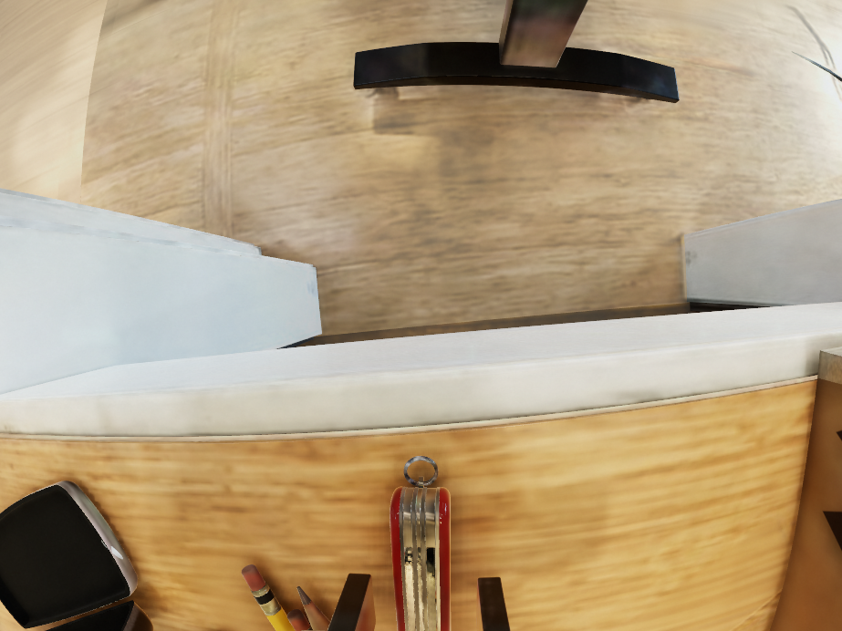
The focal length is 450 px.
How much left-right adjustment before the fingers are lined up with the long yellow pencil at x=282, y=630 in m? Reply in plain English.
Close to 0.057 m to the left.
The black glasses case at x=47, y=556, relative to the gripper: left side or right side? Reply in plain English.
Left, I think.
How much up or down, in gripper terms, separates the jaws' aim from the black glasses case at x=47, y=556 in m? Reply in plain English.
0.030 m down in the tool frame.
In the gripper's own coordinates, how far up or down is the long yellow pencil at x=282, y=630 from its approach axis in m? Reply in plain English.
Moving 0.030 m down aligns it.
